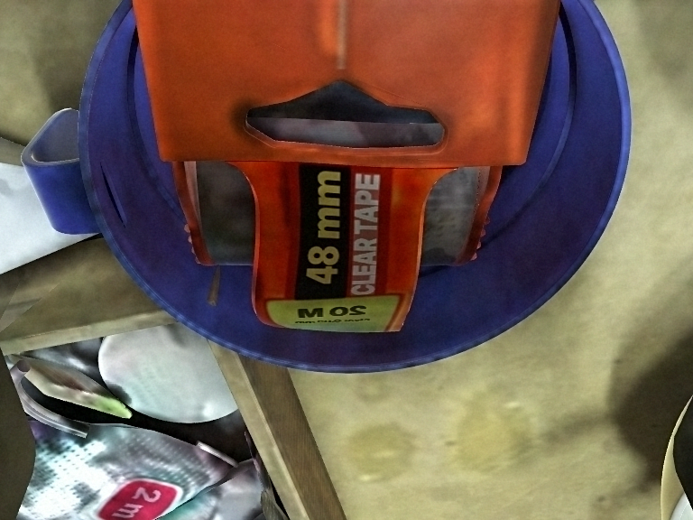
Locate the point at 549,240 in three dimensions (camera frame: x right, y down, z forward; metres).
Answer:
(0.047, -0.004, 0.173)

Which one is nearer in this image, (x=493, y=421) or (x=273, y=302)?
(x=273, y=302)

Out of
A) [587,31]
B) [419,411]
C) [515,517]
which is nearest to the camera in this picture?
[587,31]

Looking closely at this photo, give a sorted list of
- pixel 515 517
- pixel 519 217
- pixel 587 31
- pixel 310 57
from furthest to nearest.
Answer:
pixel 515 517 > pixel 519 217 > pixel 587 31 > pixel 310 57

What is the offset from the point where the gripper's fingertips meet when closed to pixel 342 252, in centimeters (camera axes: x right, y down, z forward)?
(-0.1, -1.0, 3.5)

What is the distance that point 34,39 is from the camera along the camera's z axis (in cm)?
17.9

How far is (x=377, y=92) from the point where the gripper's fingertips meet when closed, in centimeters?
3.6

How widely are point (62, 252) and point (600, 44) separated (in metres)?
0.15

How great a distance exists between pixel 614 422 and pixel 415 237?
0.17 metres

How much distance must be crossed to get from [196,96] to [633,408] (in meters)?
0.21

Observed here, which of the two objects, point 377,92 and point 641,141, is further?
point 641,141

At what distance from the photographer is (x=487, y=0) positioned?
10.3 centimetres

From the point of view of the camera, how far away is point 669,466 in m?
0.22

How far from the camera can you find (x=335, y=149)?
0.12 meters

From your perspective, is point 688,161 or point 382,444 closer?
point 688,161

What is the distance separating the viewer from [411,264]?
0.14 meters

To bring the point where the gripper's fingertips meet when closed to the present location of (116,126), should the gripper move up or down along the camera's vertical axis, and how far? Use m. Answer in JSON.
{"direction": "up", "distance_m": 0.038}

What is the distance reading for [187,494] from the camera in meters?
0.23

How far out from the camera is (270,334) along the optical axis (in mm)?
183

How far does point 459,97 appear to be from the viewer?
0.11 m

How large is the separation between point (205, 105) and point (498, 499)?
23.0cm

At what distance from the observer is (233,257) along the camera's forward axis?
15.7 centimetres

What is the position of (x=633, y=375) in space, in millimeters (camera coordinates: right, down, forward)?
(95, 38, 252)

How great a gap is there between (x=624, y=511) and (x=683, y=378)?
0.246 feet

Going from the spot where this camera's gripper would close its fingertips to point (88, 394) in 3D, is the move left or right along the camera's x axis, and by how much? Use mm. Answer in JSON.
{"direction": "left", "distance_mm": 72}

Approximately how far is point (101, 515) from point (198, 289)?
0.328ft

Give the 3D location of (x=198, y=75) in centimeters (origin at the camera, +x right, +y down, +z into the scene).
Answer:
(-2.2, -2.7, 10.9)
